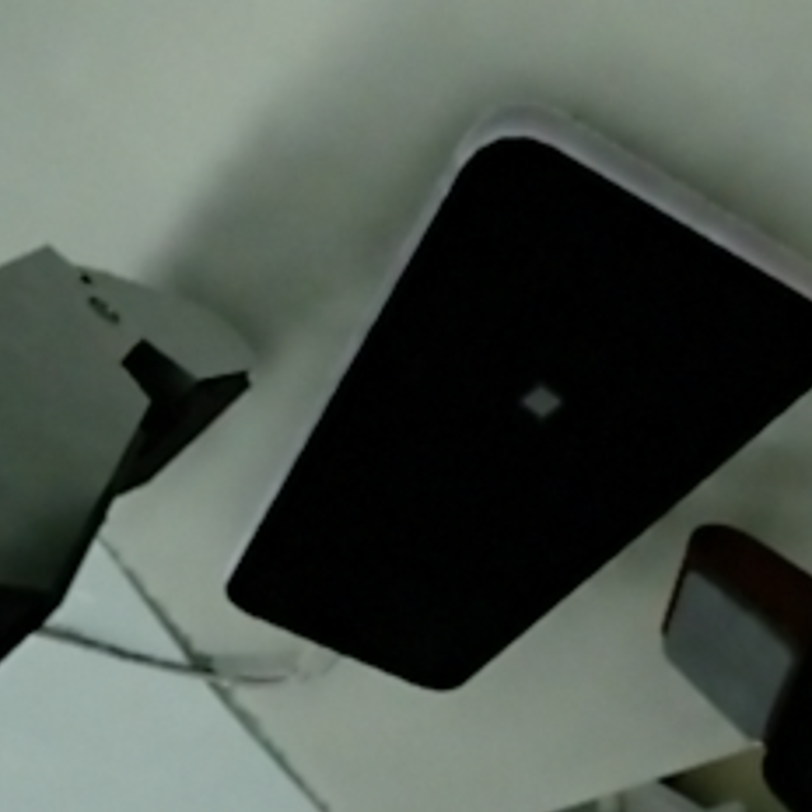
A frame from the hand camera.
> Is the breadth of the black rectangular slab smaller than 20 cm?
yep
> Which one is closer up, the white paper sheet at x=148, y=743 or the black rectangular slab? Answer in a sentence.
It's the black rectangular slab.
